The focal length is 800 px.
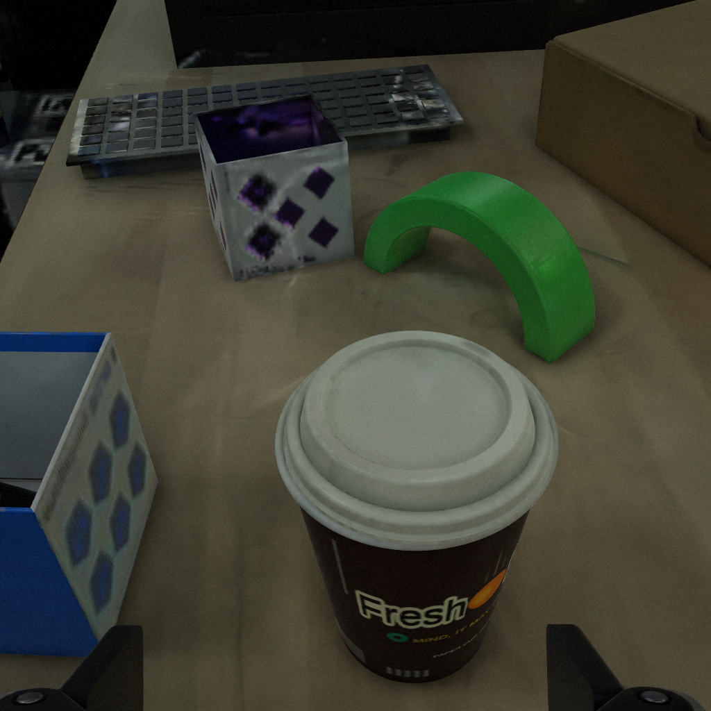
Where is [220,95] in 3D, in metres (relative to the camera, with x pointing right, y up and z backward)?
(-0.113, 0.217, -0.672)

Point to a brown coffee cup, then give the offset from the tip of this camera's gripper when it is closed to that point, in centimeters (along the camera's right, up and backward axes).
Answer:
(396, 609), offset (1.5, -1.3, -7.1)

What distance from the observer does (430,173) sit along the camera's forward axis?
23.62 inches

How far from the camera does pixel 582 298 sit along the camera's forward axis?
43.6 centimetres

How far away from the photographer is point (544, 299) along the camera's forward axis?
41.6 centimetres

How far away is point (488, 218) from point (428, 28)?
0.414 meters

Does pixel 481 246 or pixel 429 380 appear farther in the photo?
pixel 481 246

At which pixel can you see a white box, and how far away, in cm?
(278, 176), 47.3 cm

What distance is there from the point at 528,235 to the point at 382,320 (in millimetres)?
98

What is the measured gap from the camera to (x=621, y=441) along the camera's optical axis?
389mm

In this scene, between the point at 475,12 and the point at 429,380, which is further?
the point at 475,12

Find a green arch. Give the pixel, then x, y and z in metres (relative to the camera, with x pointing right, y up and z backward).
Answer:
[545, 287], at (0.099, 0.035, -0.417)

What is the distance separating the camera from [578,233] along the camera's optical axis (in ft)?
1.736

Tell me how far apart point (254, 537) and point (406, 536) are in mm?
152

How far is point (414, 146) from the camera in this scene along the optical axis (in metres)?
0.634

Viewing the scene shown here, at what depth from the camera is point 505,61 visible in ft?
2.483

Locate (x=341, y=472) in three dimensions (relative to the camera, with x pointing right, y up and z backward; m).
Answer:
(-0.004, -0.033, -0.224)

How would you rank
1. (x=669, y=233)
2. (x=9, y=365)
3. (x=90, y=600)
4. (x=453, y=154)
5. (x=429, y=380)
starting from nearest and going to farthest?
(x=429, y=380), (x=90, y=600), (x=9, y=365), (x=669, y=233), (x=453, y=154)

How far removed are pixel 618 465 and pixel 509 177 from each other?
0.917ft

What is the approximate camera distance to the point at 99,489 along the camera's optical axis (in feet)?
1.013
